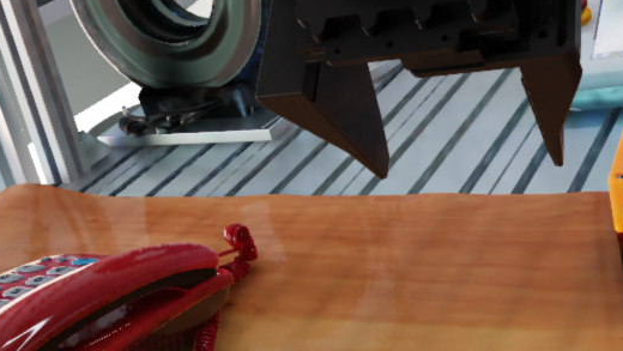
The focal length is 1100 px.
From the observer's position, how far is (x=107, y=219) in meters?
0.883

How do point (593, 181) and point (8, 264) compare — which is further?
point (8, 264)

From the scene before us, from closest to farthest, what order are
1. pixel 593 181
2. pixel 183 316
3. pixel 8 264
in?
pixel 183 316 < pixel 593 181 < pixel 8 264

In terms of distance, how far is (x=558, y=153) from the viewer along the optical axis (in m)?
0.429

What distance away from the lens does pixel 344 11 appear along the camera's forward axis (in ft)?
1.275

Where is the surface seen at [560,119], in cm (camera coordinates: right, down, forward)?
(9.2, -2.1, 40.3)

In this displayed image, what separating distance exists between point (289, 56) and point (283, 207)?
406 millimetres

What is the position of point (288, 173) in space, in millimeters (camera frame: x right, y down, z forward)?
(-19, -2, 888)

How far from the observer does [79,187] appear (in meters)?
0.972

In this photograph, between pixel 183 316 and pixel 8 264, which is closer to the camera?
pixel 183 316

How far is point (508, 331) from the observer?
0.596 metres

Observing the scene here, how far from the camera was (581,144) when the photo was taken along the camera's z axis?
2.632 feet

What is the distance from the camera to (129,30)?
1.029m

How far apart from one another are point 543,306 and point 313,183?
11.18 inches

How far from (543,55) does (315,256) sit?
1.272ft

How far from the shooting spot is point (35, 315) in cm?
56.3

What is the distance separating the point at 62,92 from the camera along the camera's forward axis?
3.210ft

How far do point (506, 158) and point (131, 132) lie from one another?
1.224 feet

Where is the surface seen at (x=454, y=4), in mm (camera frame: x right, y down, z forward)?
(49, -59, 372)

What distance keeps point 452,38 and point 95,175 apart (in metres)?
0.667

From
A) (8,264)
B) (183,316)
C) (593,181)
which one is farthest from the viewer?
(8,264)

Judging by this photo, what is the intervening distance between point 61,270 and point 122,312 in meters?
0.088
